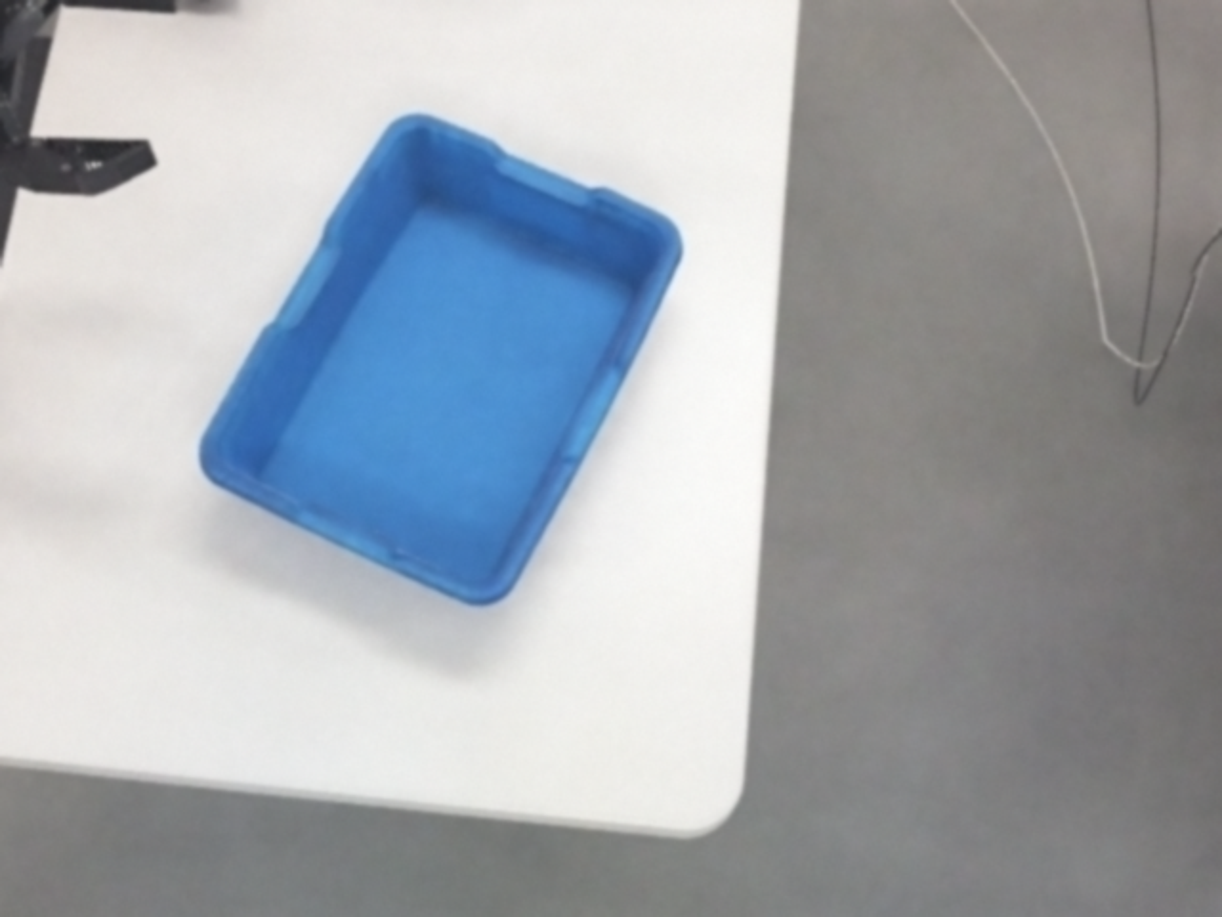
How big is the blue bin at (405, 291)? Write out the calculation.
Real span ~ 31.8 cm
Edges: (343, 548), (535, 164)
Span in pixels = sqrt((535 - 343)**2 + (548 - 164)**2) = 429 px
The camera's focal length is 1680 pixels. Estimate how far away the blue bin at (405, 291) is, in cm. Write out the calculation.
Distance from the camera = focal length * real span / span in pixels = 1680 * 31.8 / 429 = 124.5 cm
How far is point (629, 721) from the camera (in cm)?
116.8
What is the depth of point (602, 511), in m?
1.220
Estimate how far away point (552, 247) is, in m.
1.287
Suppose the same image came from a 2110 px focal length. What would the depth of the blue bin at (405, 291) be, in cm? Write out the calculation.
Distance from the camera = focal length * real span / span in pixels = 2110 * 31.8 / 429 = 156.4 cm
